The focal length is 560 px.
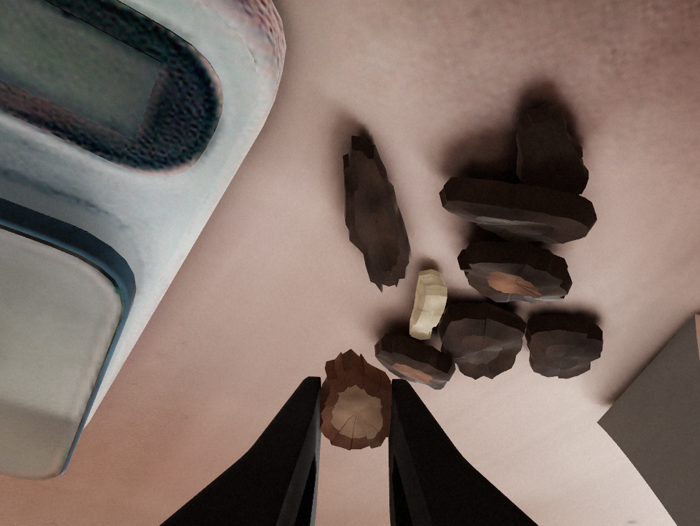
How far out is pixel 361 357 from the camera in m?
0.106

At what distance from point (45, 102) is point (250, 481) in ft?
0.241

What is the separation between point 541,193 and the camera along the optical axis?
0.365ft

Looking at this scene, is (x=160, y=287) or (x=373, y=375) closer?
(x=373, y=375)

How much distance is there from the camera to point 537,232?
120 mm

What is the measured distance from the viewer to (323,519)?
0.283m

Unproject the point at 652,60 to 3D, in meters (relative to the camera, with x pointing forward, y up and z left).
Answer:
(0.103, 0.037, -0.056)

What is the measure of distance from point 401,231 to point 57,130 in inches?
2.84

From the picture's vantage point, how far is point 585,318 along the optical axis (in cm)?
15.8

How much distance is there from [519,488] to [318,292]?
152 mm

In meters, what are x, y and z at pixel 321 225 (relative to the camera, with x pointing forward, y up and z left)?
(0.137, 0.009, 0.007)

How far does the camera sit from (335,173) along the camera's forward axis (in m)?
0.125

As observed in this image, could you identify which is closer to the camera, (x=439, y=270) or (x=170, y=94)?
(x=170, y=94)

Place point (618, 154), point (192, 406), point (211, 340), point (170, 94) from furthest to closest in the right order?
1. point (192, 406)
2. point (211, 340)
3. point (618, 154)
4. point (170, 94)

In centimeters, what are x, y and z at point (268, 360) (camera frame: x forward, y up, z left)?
(18.1, -3.2, 2.7)

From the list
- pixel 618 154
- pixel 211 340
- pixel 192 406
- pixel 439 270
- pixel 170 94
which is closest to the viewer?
pixel 170 94

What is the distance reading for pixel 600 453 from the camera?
216 millimetres

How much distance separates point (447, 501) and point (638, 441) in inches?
4.86

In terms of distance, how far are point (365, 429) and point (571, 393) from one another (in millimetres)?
103

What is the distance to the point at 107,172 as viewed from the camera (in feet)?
0.352

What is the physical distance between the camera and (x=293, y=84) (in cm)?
11.0

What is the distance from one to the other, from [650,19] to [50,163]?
113mm

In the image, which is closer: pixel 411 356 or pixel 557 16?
pixel 557 16
